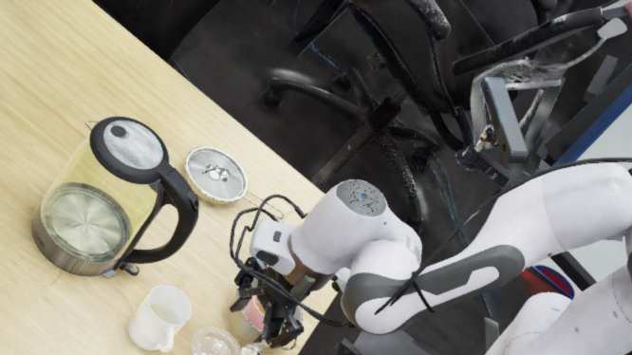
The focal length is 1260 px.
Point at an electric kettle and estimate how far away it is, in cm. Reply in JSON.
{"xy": [131, 158], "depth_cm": 182.0}
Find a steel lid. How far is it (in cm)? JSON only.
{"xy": [205, 167], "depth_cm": 220.4}
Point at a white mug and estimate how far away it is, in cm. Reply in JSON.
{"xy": [154, 321], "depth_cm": 189.0}
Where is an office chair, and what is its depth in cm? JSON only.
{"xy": [454, 76], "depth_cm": 334.3}
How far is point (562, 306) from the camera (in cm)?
195.0
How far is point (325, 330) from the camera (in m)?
3.27
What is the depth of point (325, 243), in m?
1.75
